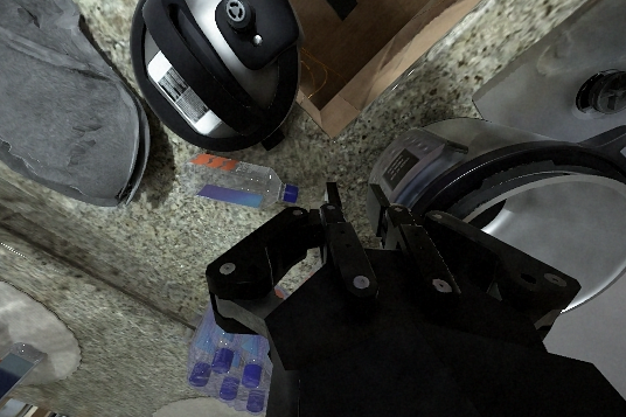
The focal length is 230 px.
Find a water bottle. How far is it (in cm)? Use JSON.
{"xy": [202, 174], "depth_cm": 35.4}
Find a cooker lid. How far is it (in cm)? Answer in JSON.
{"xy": [220, 55], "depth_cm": 28.7}
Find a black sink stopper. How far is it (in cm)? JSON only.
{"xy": [605, 96], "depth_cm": 47.7}
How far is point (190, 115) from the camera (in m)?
0.324
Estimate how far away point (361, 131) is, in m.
0.380
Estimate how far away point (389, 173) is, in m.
0.290
